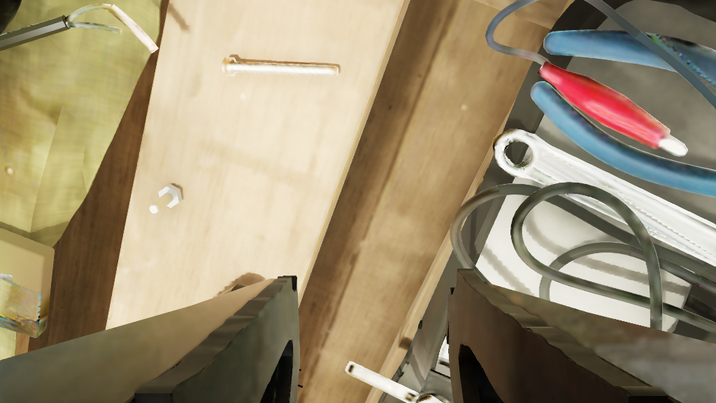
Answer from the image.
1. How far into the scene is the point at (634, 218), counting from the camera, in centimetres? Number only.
23.5
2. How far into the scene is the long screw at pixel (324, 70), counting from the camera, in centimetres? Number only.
26.4
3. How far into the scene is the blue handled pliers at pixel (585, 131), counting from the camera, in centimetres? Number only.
23.0
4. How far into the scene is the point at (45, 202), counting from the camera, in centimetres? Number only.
32.3
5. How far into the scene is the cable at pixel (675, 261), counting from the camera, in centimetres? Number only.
24.4
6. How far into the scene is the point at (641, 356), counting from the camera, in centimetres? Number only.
5.1
